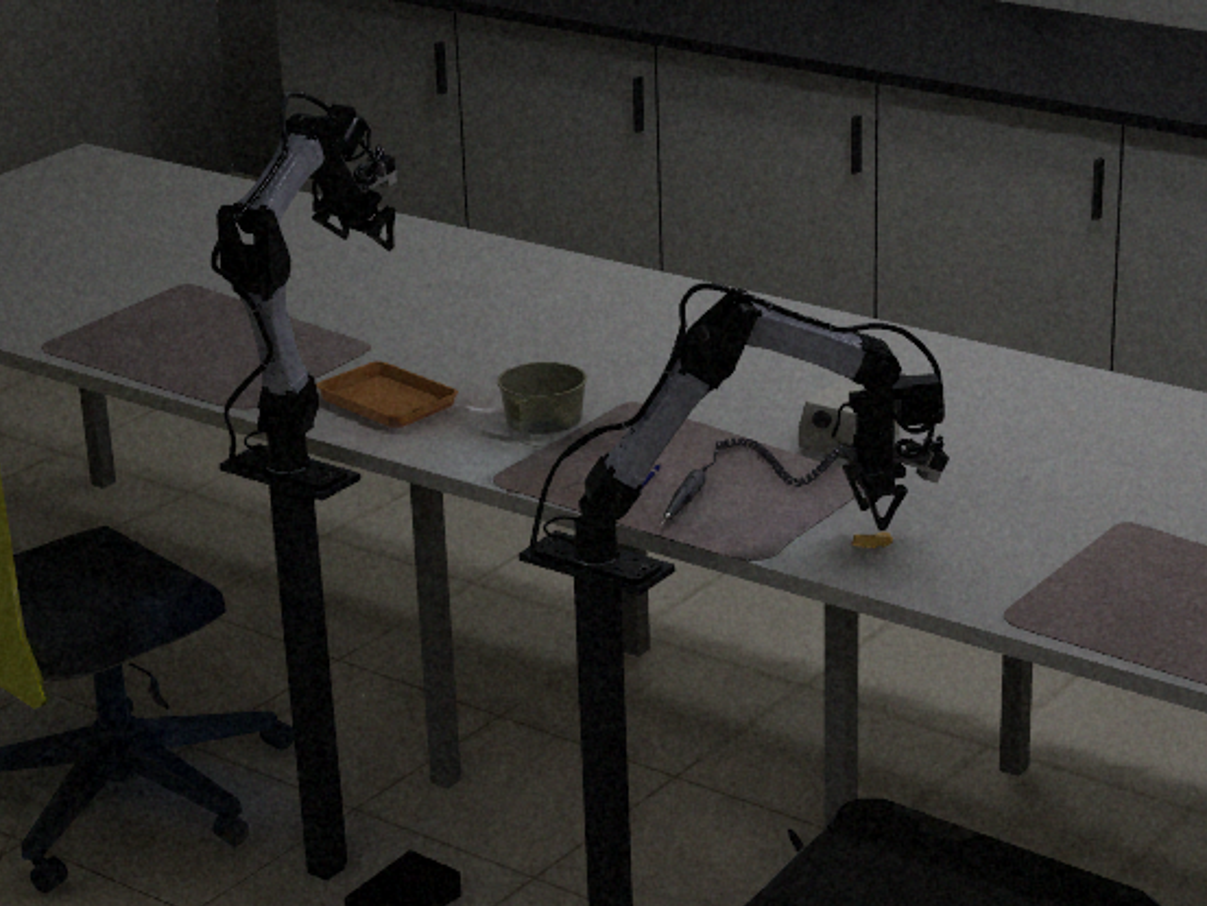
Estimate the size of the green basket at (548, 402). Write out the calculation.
True span ≈ 13.5 cm
Opposite edges: (502, 398), (582, 398)
Span in the image = 582 - 502 = 80 px
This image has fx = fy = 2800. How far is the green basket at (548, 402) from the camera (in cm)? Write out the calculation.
Depth = focal length · true span / span in the image = 2800 · 13.5 / 80 = 472.5 cm
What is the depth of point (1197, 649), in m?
3.923
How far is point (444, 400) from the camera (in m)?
4.759
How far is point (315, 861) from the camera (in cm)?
485.5
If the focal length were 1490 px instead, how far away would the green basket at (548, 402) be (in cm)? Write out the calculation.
Depth = focal length · true span / span in the image = 1490 · 13.5 / 80 = 251.4 cm
